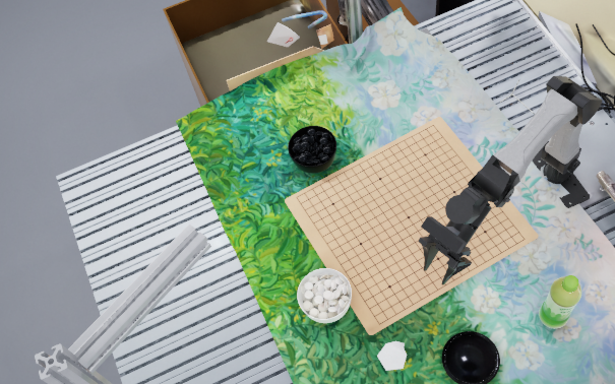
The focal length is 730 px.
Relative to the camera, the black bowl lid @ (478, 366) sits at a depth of 165 cm.
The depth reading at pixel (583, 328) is 167 cm.
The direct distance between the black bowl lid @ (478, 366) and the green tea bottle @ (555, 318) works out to 20 cm.
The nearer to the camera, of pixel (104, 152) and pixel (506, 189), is pixel (506, 189).
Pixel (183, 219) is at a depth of 193 cm.
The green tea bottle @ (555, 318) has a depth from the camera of 162 cm.
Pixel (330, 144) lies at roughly 196 cm from the camera.
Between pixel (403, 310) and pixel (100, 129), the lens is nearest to pixel (403, 310).
